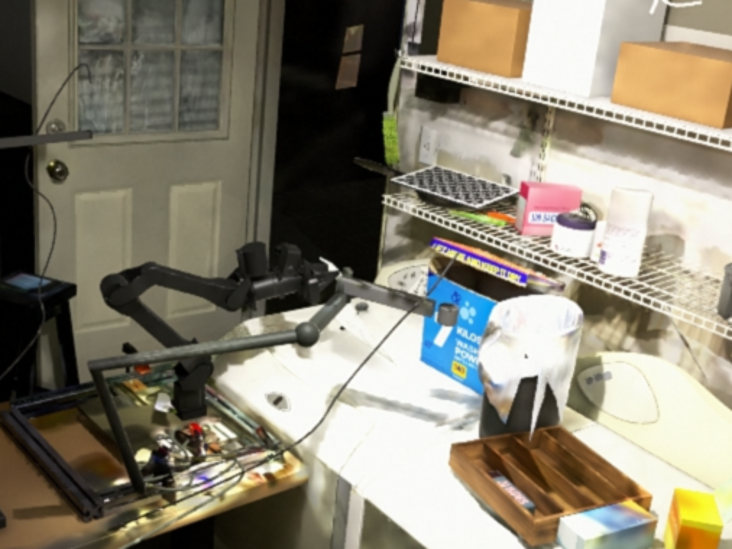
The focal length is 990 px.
Which is closer to the camera if you compare the box near [695, 88] and the spot at [152, 33]?
=> the box near [695, 88]
State how much farther from the camera the spot at [152, 98] is than the spot at [476, 434].
=> 4.5 feet
How far does the spot at [62, 241] sit from the brown wooden organizer tray near [554, 467]?
=> 6.9 feet
Is the gap between the camera and the trash bin near [528, 373] smaller than 3 feet?
=> no
Say which is more distant from the camera: the brown wooden organizer tray near [554, 467] or the spot at [62, 241].
=> the spot at [62, 241]
How far from the box near [695, 88] is the trash bin near [528, 373]?
=> 2.3 feet
What is the true 3D distance from the spot at [713, 156] to the spot at [476, 434]?
=> 3.0 feet
